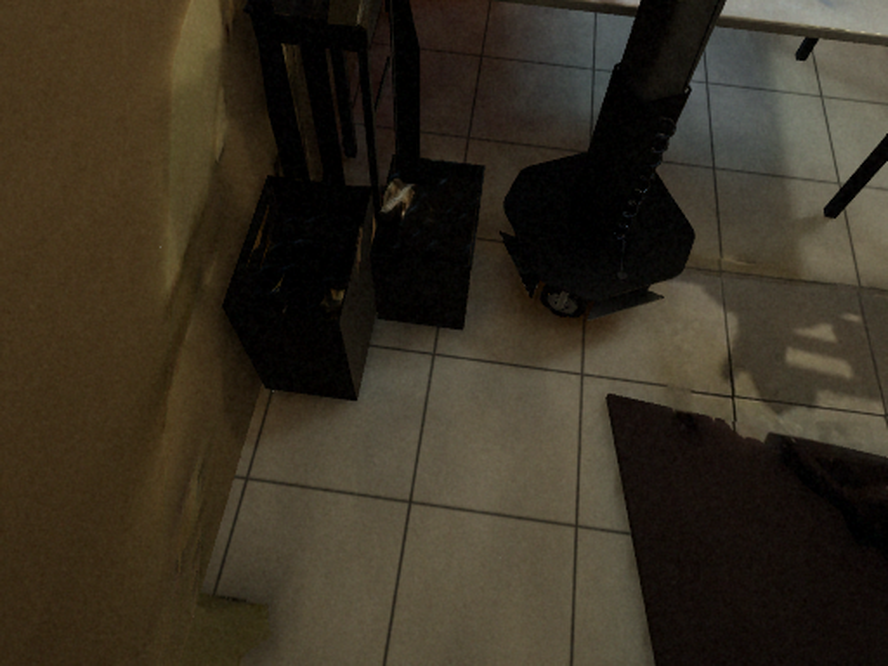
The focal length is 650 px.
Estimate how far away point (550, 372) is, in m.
2.02
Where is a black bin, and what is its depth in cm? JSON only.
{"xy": [408, 278], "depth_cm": 185.2}
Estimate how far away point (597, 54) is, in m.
2.73
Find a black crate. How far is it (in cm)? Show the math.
Position in the image: (278, 356)
Endpoints: (287, 391), (316, 182)
Span in pixels = √((316 - 287)² + (391 - 182)²) = 211 px
Actual span ≈ 61.8 cm
Distance from the camera = focal length × actual span / span in pixels = 650 × 61.8 / 211 = 190.4 cm
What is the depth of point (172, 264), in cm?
128.7
